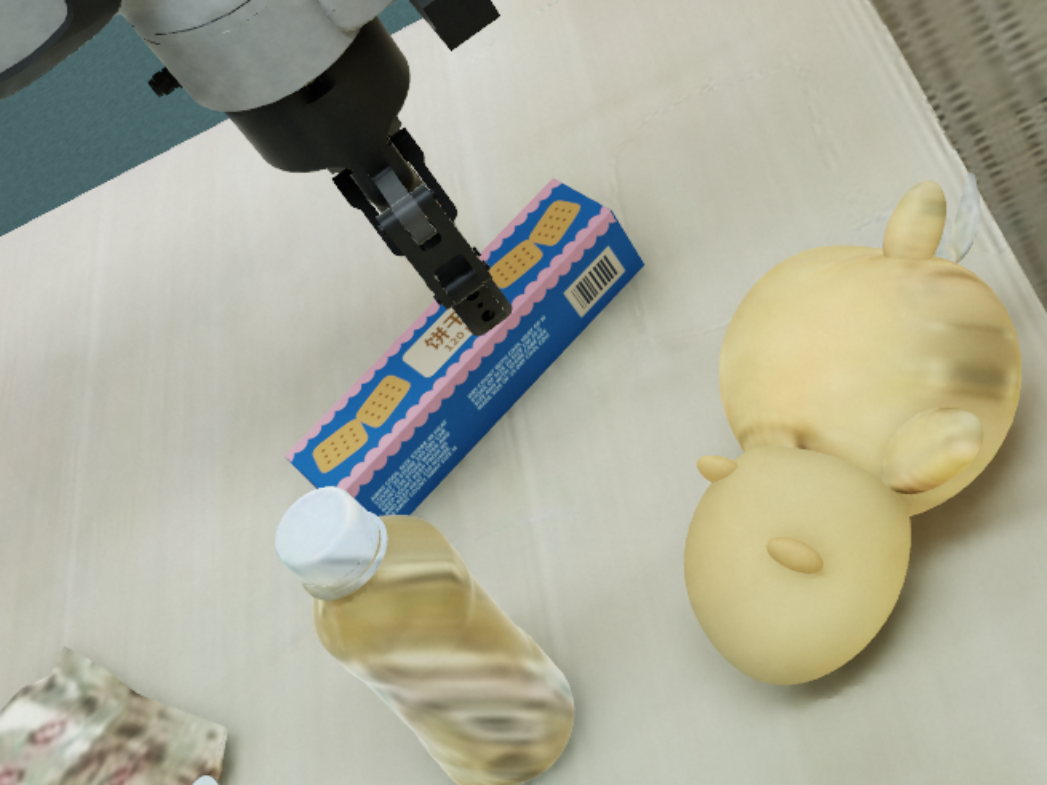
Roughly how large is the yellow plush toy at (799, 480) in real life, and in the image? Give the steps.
Physical size ≈ 21.3 cm
Edge pixels: (702, 629), (979, 207)
Apparent size = √((979 − 702)² + (629 − 207)²) = 505 px
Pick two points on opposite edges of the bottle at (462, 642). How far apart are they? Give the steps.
Physical size ≈ 6.1 cm
Edge pixels: (393, 711), (500, 606)
Apparent size = √((500 − 393)² + (711 − 606)²) = 150 px
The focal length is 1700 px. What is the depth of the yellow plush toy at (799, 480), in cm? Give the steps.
Depth = focal length × physical size ÷ apparent size = 1700 × 21.3 ÷ 505 = 71.7 cm
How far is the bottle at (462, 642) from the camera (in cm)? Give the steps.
Depth = focal length × physical size ÷ apparent size = 1700 × 6.1 ÷ 150 = 69.1 cm
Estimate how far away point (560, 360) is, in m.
0.93
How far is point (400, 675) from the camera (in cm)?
68.5
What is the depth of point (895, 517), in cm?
69.7
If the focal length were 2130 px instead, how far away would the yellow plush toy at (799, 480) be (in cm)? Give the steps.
Depth = focal length × physical size ÷ apparent size = 2130 × 21.3 ÷ 505 = 89.8 cm
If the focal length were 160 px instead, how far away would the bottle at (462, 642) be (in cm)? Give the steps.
Depth = focal length × physical size ÷ apparent size = 160 × 6.1 ÷ 150 = 6.5 cm
